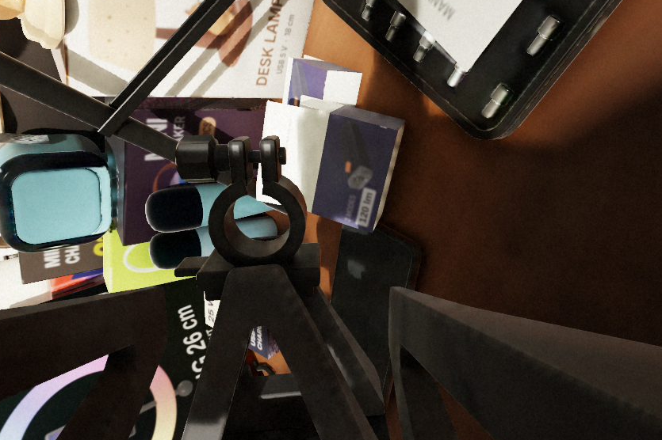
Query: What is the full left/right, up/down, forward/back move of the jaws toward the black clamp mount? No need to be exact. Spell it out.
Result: Two centimetres to the left, one centimetre up, two centimetres forward.
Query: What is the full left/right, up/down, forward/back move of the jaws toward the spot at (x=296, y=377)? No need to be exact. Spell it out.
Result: Zero centimetres to the right, two centimetres down, one centimetre forward.
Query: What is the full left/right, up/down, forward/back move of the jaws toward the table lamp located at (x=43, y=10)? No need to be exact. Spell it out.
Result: Sixteen centimetres to the left, ten centimetres up, sixteen centimetres forward.
